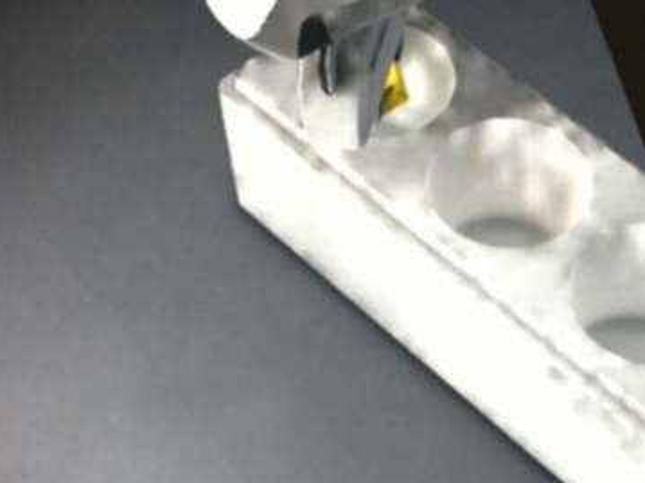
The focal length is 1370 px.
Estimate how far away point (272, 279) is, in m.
0.969
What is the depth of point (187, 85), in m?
1.061
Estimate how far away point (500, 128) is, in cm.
88.1
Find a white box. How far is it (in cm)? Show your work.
Location: (629, 356)
Endpoints: (411, 351), (596, 136)
Apparent size = sqrt((596 - 411)^2 + (351 - 136)^2) = 284 px
Real size ≈ 18.6 cm
Distance from the camera = focal length * real size / apparent size = 1370 * 18.6 / 284 = 89.7 cm
